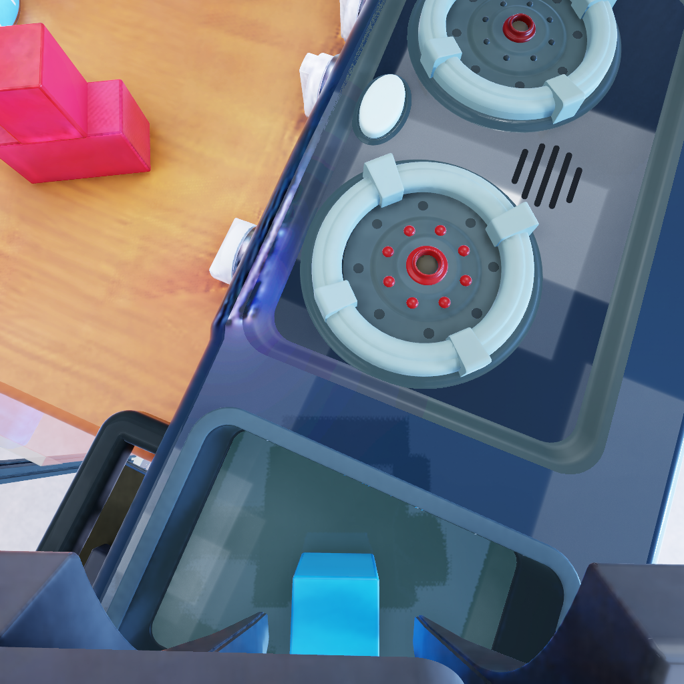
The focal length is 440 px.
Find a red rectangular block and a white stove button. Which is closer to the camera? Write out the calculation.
Red rectangular block: at (128, 135), depth ≈ 20.0 cm
White stove button: at (384, 97), depth ≈ 17.8 cm
Comparison: 17.8 < 20.0
Closer: white stove button
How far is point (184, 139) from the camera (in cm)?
22.6
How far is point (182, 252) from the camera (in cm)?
21.3
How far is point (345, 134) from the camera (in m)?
0.179
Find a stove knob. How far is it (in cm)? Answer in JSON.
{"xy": [311, 63], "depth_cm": 19.7}
